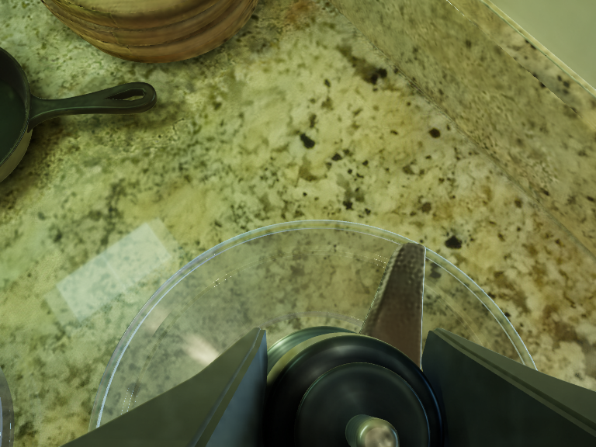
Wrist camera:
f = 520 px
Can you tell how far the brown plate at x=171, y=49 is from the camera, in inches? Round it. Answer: 17 in.
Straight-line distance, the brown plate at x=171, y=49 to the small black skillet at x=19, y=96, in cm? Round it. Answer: 14 cm.
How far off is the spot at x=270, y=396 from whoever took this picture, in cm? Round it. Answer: 10 cm.
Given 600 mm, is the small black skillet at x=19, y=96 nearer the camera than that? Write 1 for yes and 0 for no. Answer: 1
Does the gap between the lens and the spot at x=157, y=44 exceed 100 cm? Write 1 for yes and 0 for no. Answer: 0
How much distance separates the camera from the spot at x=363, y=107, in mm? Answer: 452 mm.
